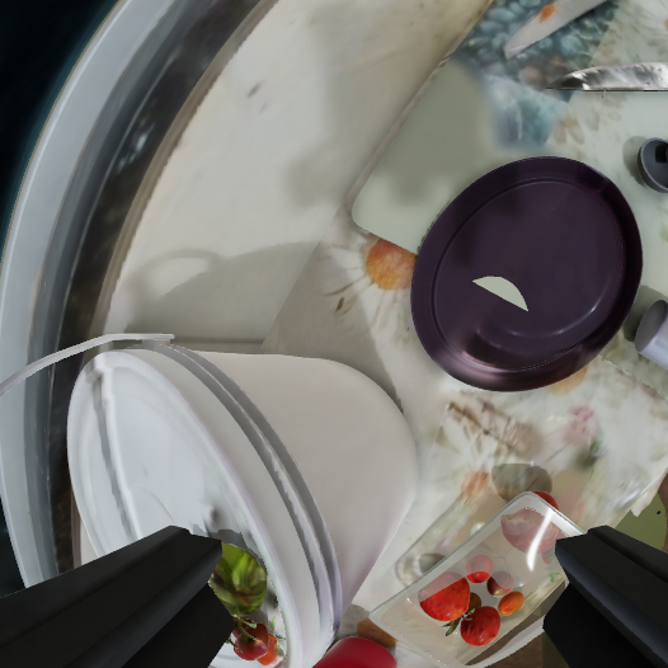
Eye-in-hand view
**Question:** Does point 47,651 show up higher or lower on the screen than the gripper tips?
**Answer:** lower

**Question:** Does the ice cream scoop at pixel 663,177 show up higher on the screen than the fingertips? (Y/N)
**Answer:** Y

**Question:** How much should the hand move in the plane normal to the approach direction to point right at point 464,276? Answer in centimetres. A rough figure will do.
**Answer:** right by 5 cm, up by 12 cm

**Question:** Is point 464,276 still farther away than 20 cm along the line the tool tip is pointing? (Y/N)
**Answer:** N

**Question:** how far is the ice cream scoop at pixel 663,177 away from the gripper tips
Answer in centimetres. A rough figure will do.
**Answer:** 30 cm

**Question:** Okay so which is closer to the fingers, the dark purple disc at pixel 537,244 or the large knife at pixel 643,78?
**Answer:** the dark purple disc

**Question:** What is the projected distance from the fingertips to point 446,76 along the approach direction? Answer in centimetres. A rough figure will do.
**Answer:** 15 cm

